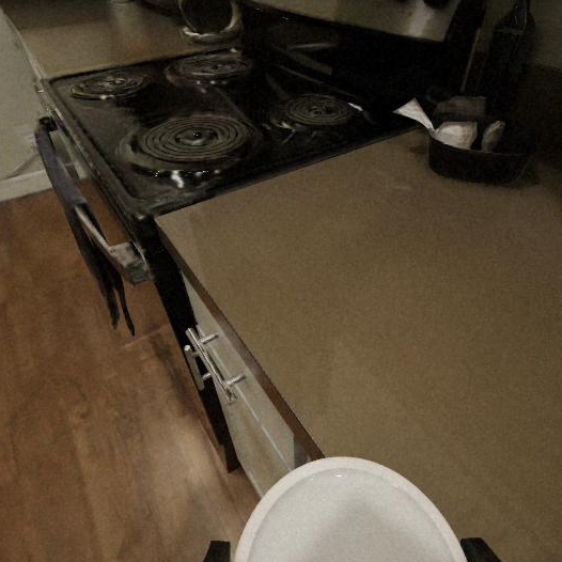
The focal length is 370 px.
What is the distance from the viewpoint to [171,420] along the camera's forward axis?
1.247 meters

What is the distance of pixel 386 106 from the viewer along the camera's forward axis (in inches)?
29.90

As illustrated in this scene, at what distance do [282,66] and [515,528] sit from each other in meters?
1.067

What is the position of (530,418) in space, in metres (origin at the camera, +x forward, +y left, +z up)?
(0.275, -0.192, -0.105)

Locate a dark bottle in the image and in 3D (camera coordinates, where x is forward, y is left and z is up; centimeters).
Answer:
(495, 83), at (60.0, -35.9, 33.0)

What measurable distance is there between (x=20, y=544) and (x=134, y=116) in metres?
1.143

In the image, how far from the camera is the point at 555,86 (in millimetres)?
568

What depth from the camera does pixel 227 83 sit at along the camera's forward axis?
89.4cm

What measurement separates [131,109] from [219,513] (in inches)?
41.56

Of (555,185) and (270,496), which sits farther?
(555,185)

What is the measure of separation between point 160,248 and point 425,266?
356 mm

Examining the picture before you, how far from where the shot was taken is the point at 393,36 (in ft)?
2.214

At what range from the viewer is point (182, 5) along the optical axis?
1122 millimetres

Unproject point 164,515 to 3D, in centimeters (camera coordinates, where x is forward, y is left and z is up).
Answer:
(104.7, 32.7, -65.8)

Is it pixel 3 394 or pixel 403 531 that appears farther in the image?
pixel 3 394

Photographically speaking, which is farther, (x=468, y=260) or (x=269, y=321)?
(x=468, y=260)

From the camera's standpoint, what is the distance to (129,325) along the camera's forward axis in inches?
33.21

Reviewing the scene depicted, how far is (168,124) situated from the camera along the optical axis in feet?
2.263
